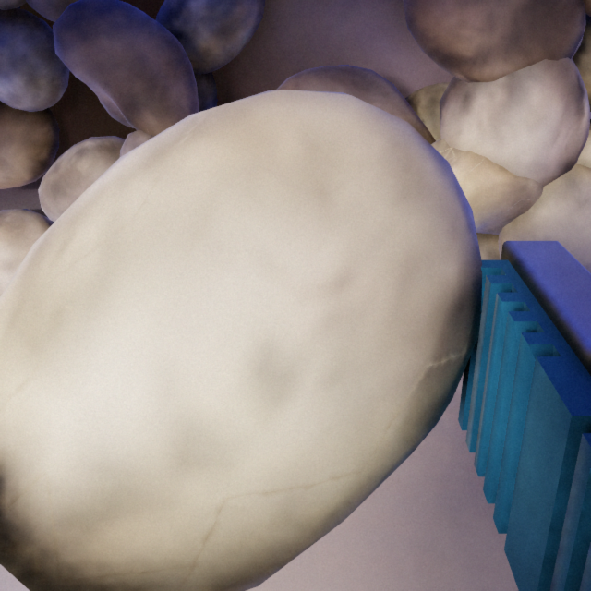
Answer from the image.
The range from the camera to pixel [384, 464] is 66 mm.
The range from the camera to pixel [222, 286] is 57 mm.
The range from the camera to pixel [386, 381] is 62 mm.
